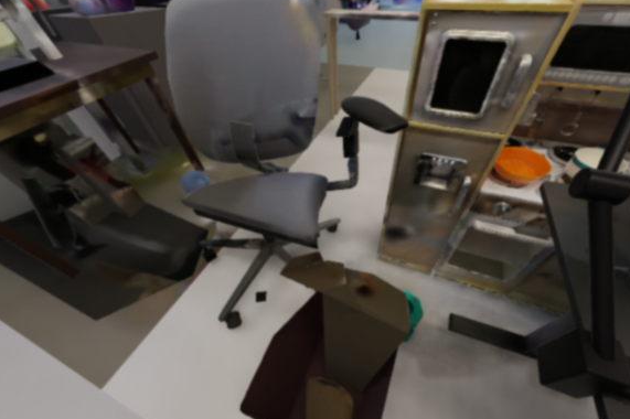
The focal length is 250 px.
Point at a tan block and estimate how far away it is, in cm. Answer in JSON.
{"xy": [332, 398], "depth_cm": 83.4}
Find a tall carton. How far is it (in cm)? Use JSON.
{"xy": [365, 317], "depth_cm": 59.9}
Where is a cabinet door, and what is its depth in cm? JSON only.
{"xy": [474, 81], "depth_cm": 58.3}
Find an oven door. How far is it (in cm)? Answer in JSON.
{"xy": [481, 245], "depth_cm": 96.1}
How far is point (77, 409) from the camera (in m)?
0.911
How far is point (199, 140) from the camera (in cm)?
91.8
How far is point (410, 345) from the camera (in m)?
1.013
